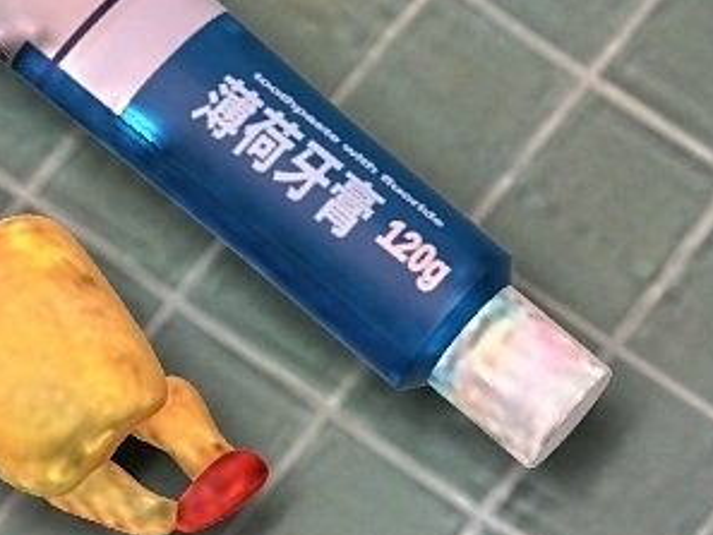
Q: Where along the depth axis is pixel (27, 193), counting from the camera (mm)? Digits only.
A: 842
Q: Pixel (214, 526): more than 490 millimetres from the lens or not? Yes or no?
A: Yes.
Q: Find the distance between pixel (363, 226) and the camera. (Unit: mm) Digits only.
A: 816
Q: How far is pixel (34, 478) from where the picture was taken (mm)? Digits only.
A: 797
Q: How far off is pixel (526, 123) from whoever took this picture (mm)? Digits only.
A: 862
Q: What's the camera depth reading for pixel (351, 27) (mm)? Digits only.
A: 865
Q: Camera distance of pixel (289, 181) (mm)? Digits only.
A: 819
